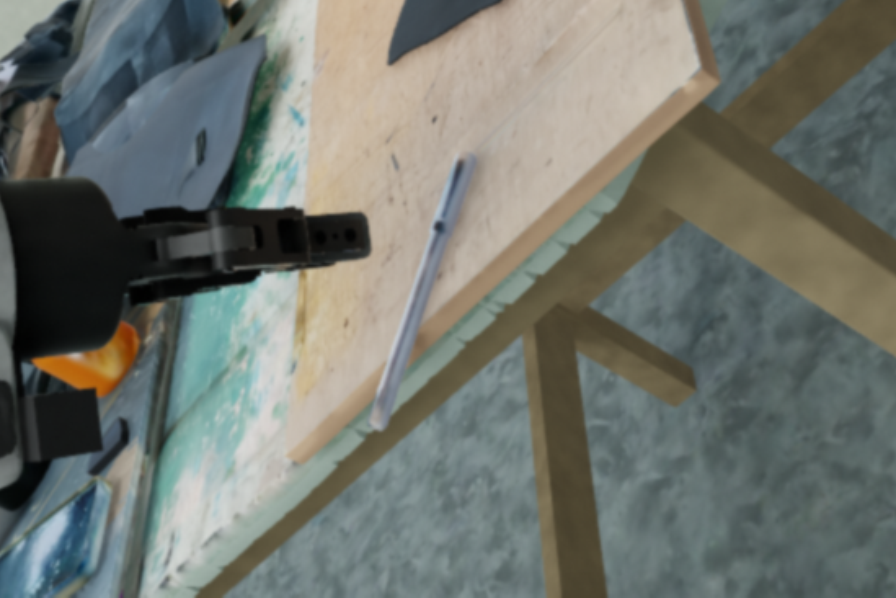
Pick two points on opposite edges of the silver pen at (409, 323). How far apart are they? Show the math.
Physical span ≈ 15.0 cm
Endpoints: (373, 429), (468, 152)
Apparent span = √((468 - 373)² + (429 - 152)²) = 293 px
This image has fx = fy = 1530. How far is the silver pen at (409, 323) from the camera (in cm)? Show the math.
Depth = focal length × physical span / apparent span = 1530 × 15.0 / 293 = 78.3 cm
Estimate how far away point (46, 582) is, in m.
0.917
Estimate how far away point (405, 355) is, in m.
0.737
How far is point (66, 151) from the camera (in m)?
1.371
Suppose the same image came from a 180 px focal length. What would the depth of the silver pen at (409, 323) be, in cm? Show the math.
Depth = focal length × physical span / apparent span = 180 × 15.0 / 293 = 9.2 cm
